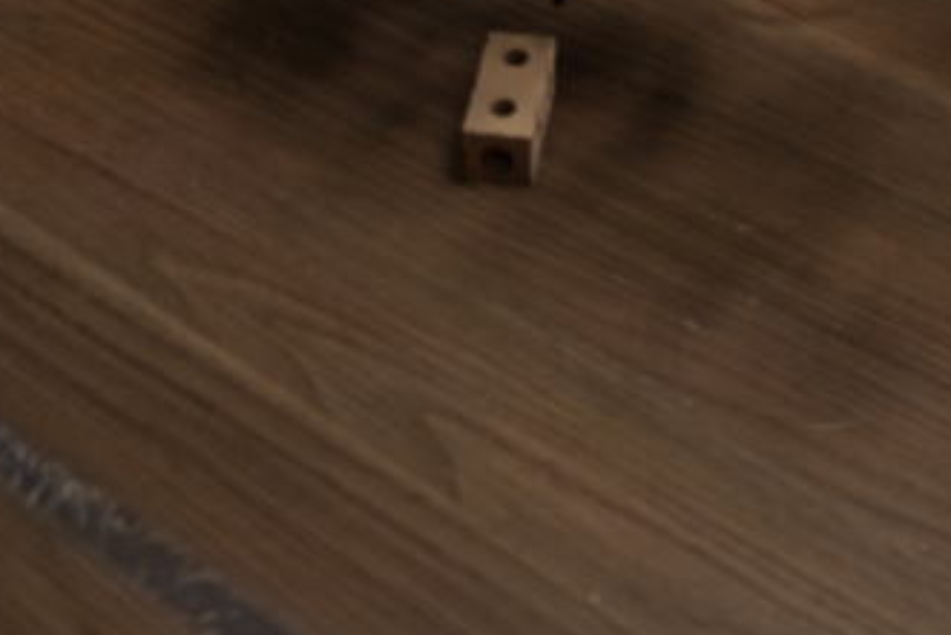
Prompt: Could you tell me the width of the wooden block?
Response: 3.2 cm

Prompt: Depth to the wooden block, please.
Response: 69.7 cm

